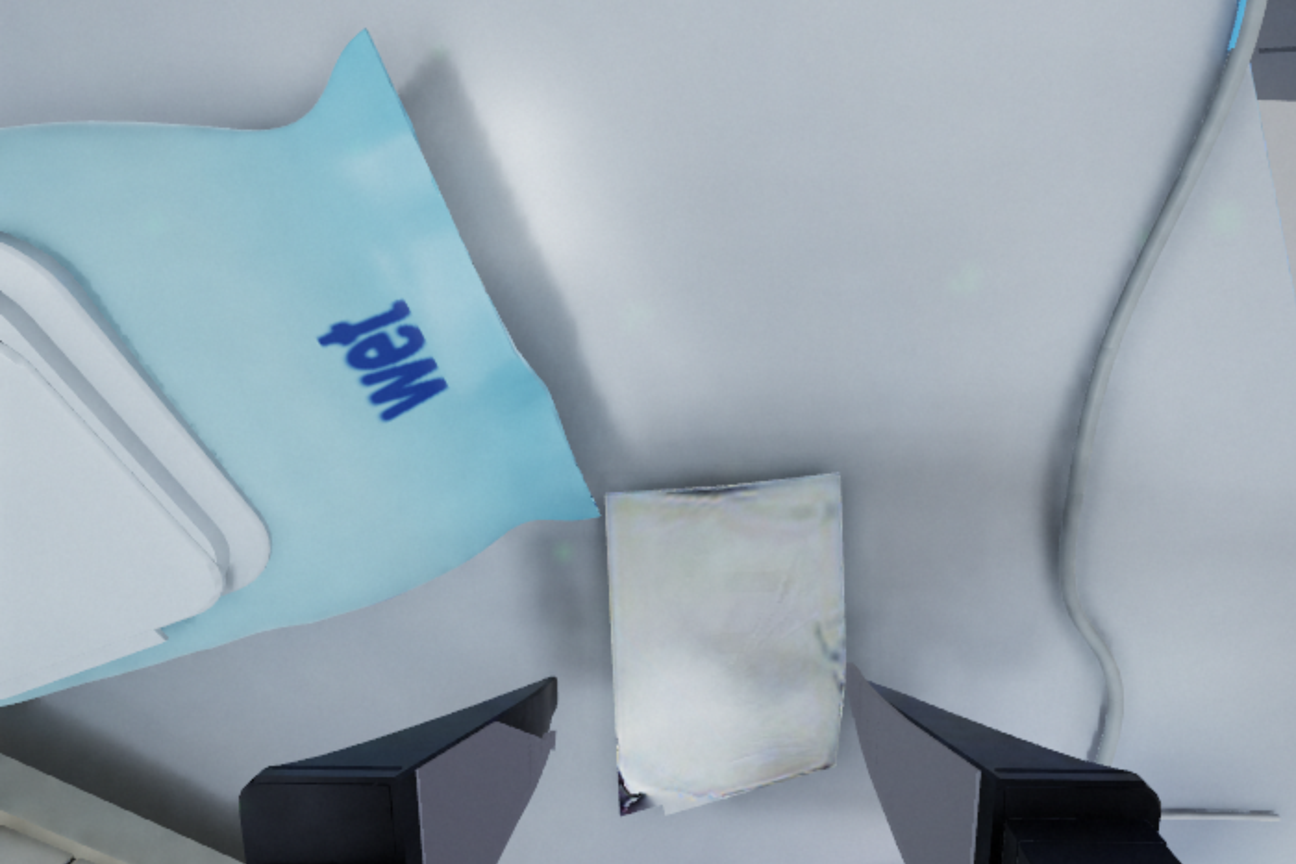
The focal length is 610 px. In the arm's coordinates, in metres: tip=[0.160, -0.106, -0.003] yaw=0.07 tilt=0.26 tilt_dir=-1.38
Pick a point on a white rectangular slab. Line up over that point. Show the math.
White rectangular slab: pixel (772, 607)
Where the gripper would land: (703, 662)
Error right in the image ~ 0.021 m
Error up in the image ~ 0.021 m
Image right, in the arm's axes = (cos(yaw), sin(yaw)) = (cos(0.07), sin(0.07)) = (0.998, 0.070)
Image up, in the arm's axes = (-sin(yaw), cos(yaw)) = (-0.070, 0.998)
Move = error right * image right + error up * image up = 0.021 * (0.998, 0.070) + 0.021 * (-0.070, 0.998) = (0.019, 0.022) m
Goal = tip + move = (0.160, -0.106) + (0.019, 0.022) = (0.179, -0.084) m
Distance to move = sqrt(0.019**2 + 0.022**2) = 0.029 m
Lined up before the move (within 0.02 m)? 0.029 >= 0.02, so no
